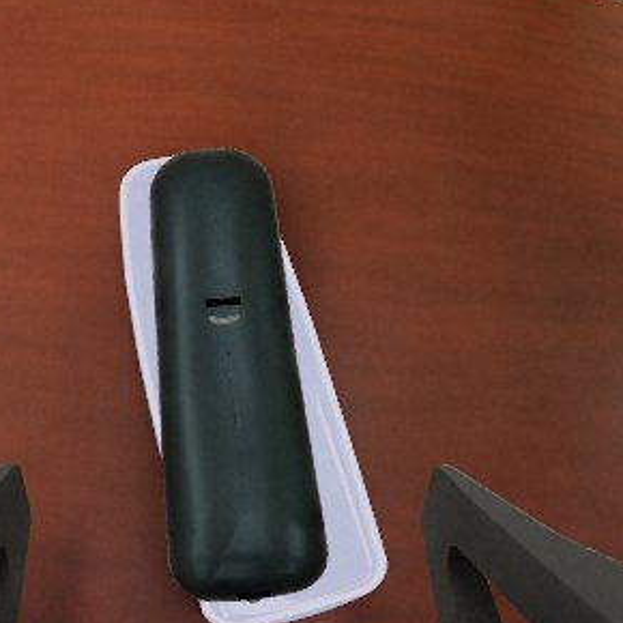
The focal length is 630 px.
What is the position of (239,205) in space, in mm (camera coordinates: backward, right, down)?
(-194, -22, -33)

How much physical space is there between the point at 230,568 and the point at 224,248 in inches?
3.64

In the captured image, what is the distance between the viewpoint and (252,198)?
197mm

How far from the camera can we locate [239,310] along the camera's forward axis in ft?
0.59

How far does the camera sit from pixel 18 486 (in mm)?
97

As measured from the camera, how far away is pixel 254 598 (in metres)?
0.15

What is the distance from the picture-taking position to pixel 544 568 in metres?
0.07

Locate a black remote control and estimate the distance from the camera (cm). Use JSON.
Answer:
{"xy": [248, 505], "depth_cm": 15.5}

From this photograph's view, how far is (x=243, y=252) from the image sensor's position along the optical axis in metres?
0.19

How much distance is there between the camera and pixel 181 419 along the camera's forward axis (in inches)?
6.62

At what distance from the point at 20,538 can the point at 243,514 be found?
67 mm

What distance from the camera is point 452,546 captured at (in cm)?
9.9

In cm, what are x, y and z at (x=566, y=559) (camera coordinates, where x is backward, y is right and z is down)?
(-7.2, 3.3, 3.2)
